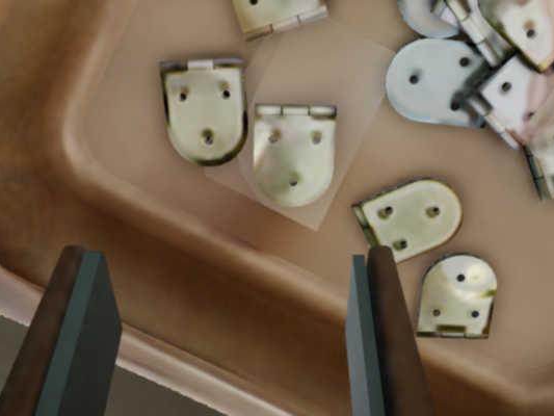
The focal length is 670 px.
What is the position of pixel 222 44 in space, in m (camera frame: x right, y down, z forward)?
(-0.021, -0.064, 0.265)

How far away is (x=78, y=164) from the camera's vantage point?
0.283 metres

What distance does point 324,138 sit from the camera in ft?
0.886

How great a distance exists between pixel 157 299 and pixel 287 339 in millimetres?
57

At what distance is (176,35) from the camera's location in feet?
0.865

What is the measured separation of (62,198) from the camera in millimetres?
278

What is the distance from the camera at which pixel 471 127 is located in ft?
0.904

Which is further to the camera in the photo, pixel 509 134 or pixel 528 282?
pixel 528 282

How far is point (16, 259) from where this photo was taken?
0.239m

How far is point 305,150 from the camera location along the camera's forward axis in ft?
0.892

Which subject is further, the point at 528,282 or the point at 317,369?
the point at 528,282

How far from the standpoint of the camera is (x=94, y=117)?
0.277 m

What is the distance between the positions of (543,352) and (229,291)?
15.1 cm

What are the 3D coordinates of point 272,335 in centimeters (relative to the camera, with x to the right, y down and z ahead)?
(-0.2, 5.3, 27.8)

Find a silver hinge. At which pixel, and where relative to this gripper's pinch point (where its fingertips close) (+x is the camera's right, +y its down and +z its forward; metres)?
[551, 182], offset (0.122, -0.025, 0.156)

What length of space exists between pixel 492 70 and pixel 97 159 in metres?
0.163

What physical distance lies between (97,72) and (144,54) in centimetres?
2.1

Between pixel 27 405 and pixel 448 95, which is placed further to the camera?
pixel 448 95
